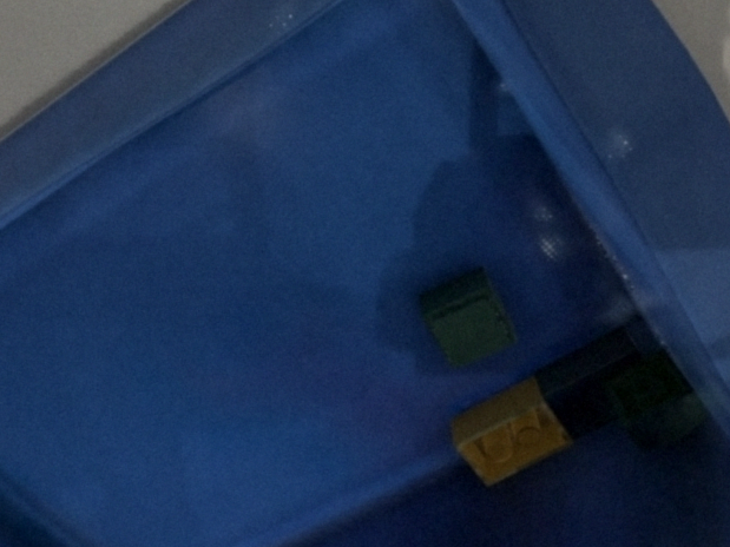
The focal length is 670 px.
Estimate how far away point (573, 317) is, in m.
0.15
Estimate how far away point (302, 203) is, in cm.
14.2
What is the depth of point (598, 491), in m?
0.15
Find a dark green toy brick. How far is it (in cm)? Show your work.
Pixel: (652, 382)
Endpoints: (634, 363), (676, 440)
Apparent size = √((676 - 634)² + (440 - 363)²) = 88 px
Physical size ≈ 1.8 cm
Depth = focal length · physical size / apparent size = 670 · 1.8 / 88 = 13.7 cm
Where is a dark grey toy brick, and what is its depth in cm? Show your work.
Pixel: (586, 413)
Endpoints: (578, 349), (615, 420)
Apparent size = √((615 - 578)² + (420 - 349)²) = 80 px
Physical size ≈ 1.8 cm
Depth = focal length · physical size / apparent size = 670 · 1.8 / 80 = 15.1 cm
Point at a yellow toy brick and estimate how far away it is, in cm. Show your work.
Pixel: (497, 445)
Endpoints: (462, 455), (551, 411)
Apparent size = √((551 - 462)² + (455 - 411)²) = 99 px
Physical size ≈ 2.4 cm
Depth = focal length · physical size / apparent size = 670 · 2.4 / 99 = 16.2 cm
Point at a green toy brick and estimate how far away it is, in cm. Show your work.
Pixel: (474, 304)
Endpoints: (449, 280), (484, 357)
Apparent size = √((484 - 449)² + (357 - 280)²) = 85 px
Physical size ≈ 1.8 cm
Depth = focal length · physical size / apparent size = 670 · 1.8 / 85 = 14.2 cm
